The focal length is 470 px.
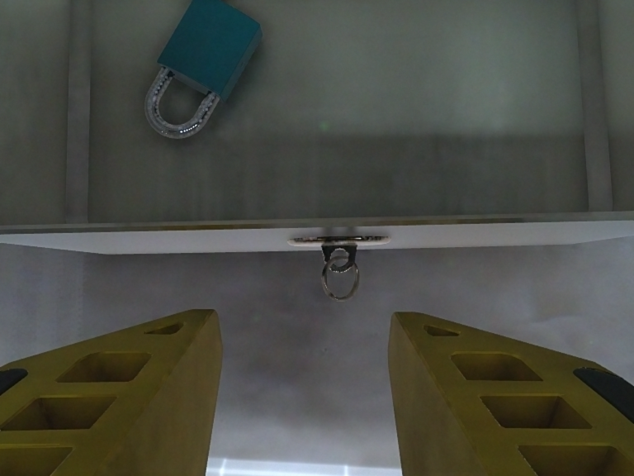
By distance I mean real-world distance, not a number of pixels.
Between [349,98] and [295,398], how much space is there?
0.097 m

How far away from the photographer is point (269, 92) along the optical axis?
15.4cm

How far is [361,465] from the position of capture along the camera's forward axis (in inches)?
5.71

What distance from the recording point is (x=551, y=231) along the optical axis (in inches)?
3.98

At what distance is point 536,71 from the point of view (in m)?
0.152

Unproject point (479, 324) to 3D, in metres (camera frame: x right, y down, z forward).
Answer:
(0.051, 0.027, 0.148)

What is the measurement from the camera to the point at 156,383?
62 mm

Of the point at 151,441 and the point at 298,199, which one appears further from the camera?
the point at 298,199

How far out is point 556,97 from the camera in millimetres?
151

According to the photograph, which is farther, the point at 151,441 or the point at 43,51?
the point at 43,51

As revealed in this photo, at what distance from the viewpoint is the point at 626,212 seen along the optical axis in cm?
8.2

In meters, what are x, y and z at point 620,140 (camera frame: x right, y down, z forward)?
(0.090, -0.029, 0.139)

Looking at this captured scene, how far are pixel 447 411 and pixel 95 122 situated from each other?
144mm

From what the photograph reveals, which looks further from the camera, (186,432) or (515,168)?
(515,168)

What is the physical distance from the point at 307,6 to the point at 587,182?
0.350 feet

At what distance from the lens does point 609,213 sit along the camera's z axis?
8.2 cm

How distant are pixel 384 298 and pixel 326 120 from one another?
60mm
